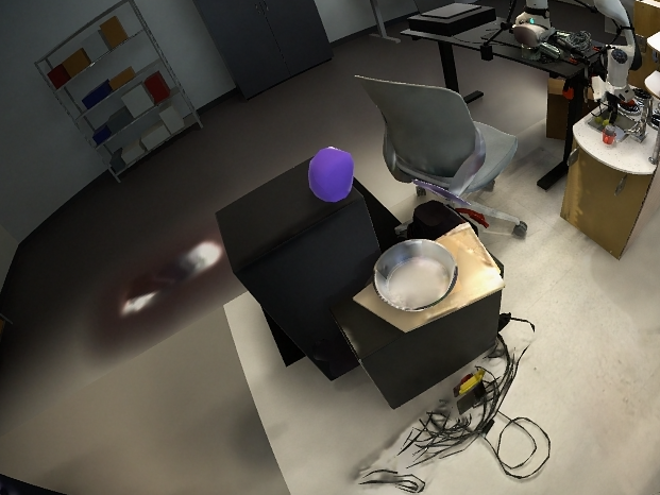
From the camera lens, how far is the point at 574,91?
1336mm

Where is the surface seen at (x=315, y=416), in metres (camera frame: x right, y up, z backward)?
(-0.059, -0.686, -1.306)

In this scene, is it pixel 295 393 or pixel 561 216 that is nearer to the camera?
pixel 295 393

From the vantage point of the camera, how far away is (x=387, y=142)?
4.613ft

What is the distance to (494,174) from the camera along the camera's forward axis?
127.1 cm

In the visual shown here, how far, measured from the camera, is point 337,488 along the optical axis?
3.570 feet

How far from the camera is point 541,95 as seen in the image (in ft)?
7.332

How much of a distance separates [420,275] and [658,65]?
1.310 m

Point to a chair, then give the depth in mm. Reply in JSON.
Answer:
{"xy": [446, 129], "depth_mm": 1101}

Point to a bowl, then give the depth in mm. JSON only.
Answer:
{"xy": [409, 288], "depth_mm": 923}

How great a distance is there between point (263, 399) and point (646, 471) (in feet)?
5.282

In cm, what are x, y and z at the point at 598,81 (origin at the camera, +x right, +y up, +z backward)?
(107.8, 66.6, -100.2)

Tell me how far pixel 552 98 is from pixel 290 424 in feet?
7.387

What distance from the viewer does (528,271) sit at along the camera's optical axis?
141.0 centimetres

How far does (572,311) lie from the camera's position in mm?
1216

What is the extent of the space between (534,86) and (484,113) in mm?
651

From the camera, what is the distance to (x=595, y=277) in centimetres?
126.0

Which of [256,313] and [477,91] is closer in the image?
[256,313]
